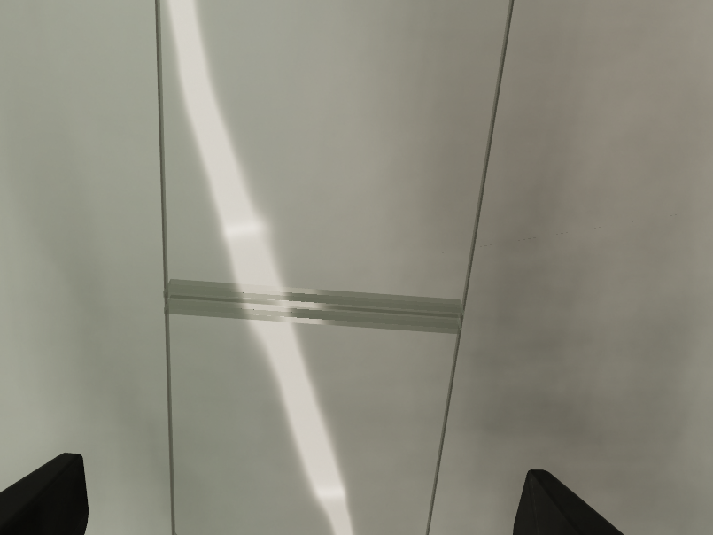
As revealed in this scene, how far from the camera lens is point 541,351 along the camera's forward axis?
0.128 metres

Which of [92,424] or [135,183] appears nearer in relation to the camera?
[135,183]

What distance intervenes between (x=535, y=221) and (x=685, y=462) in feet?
0.205

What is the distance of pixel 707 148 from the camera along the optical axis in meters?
0.111

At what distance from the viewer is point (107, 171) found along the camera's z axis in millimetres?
112

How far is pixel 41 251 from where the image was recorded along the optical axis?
119 millimetres

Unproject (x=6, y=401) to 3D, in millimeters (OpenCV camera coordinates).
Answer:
(-67, 26, 133)

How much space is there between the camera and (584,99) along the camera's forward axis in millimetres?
108

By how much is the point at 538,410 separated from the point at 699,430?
3.2cm

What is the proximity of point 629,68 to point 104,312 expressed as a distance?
0.095 m

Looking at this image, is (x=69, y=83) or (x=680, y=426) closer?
(x=69, y=83)

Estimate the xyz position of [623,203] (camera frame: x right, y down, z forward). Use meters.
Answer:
(0.043, -0.010, 0.115)

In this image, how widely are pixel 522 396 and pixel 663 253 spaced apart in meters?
0.036

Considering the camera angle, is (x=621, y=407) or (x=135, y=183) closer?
(x=135, y=183)

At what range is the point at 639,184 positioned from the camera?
0.373ft

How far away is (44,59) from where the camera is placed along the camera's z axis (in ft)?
0.343

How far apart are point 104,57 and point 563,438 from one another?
0.106 metres

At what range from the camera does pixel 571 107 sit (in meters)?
0.108

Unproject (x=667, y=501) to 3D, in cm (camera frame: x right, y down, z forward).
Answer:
(6.3, 4.8, 14.4)

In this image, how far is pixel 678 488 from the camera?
5.61 inches

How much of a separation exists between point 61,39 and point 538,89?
0.072 metres
